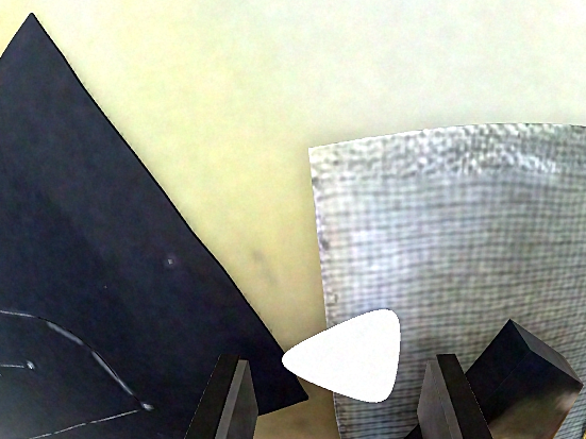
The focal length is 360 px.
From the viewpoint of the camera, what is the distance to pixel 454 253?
11.3 cm

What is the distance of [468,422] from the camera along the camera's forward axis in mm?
76

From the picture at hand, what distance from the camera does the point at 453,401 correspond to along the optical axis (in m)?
0.08

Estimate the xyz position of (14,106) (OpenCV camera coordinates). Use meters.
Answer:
(-0.112, -0.047, 0.111)

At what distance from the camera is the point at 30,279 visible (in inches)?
5.43

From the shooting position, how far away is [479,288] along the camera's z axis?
11.7 centimetres

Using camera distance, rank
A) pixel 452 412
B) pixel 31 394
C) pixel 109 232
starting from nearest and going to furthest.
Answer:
pixel 452 412, pixel 109 232, pixel 31 394

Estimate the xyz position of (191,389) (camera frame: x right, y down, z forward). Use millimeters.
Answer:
(-47, 75, 148)

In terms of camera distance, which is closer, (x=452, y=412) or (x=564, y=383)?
(x=452, y=412)

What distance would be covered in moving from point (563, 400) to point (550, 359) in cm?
2.7

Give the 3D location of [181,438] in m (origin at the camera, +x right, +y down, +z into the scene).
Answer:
(-0.063, 0.114, 0.163)

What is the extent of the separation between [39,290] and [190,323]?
79 mm

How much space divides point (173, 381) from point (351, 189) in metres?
0.12

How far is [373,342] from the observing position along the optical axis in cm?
12.1

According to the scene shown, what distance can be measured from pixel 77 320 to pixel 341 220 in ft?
0.41

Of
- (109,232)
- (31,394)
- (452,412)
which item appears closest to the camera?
(452,412)

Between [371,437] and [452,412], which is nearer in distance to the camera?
[452,412]

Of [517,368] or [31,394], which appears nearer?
[517,368]

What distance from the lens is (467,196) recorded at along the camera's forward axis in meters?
0.11

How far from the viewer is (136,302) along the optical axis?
13.4cm

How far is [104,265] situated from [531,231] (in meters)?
0.16

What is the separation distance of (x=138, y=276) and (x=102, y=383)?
0.249 ft

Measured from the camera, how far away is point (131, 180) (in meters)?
0.12
